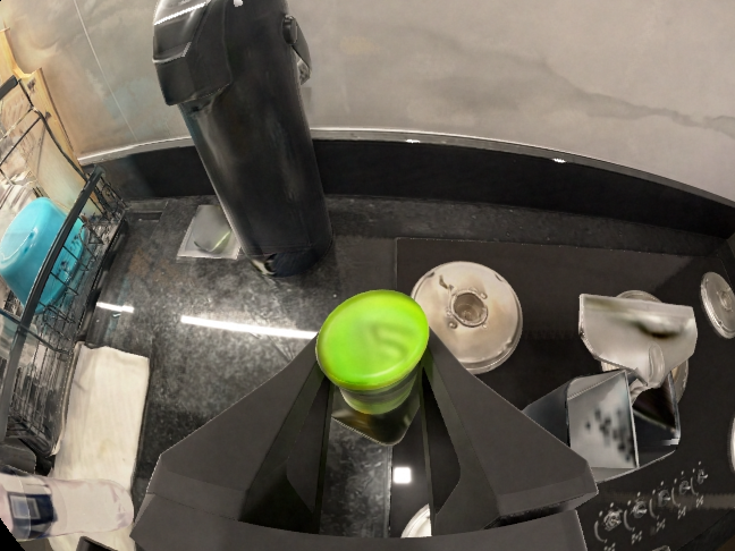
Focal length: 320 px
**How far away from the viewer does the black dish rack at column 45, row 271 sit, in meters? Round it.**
0.26

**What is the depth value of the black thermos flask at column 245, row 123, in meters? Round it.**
0.20

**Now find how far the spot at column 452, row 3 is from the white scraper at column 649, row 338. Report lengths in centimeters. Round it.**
34

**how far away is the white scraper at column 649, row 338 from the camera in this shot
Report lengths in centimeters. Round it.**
18

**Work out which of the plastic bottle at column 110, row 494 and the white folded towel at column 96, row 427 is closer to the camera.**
plastic bottle

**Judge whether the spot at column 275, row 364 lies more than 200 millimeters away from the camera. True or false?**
True.

